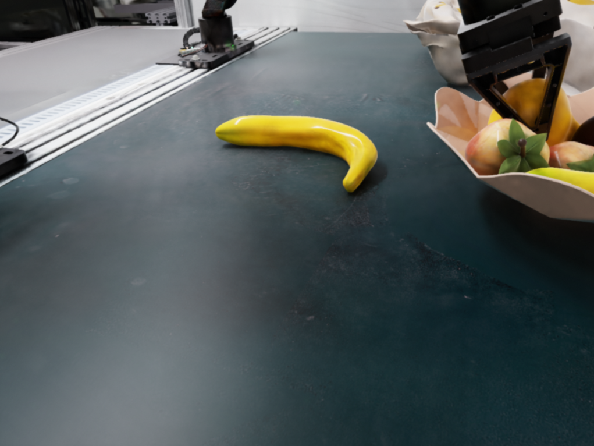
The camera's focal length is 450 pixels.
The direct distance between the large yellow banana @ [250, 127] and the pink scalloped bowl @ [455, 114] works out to twenty centimetres.
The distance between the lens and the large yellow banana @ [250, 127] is forty-eight centimetres.
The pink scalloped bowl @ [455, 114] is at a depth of forty centimetres.
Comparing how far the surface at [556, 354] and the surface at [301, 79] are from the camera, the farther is the surface at [301, 79].
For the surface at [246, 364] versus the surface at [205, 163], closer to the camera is the surface at [246, 364].
